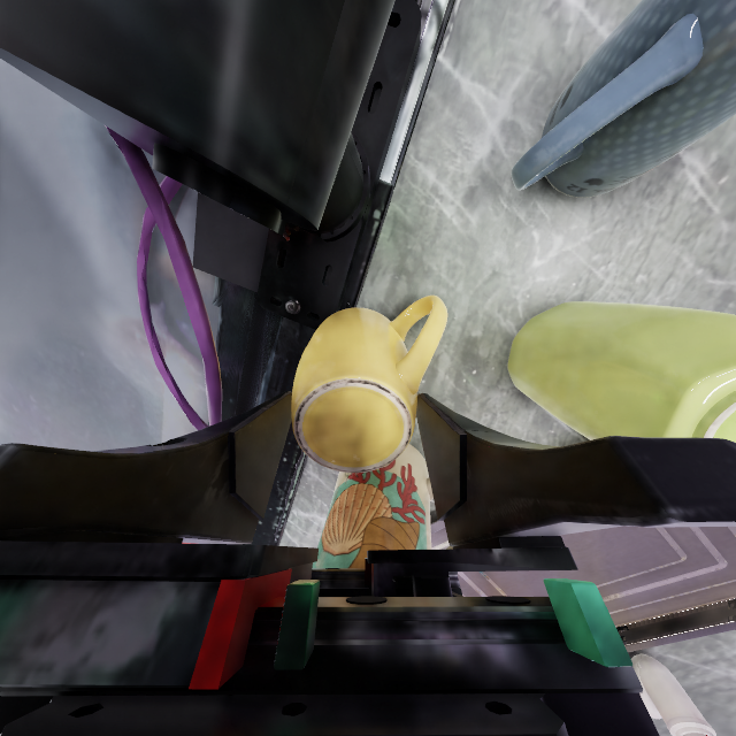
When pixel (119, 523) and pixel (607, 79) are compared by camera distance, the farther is pixel (607, 79).
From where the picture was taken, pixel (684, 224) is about 147 mm away.
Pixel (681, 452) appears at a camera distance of 35 mm.
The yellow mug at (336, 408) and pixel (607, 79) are 192 mm apart.
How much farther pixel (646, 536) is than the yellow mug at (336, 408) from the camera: 112 mm.
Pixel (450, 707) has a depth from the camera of 22 mm.
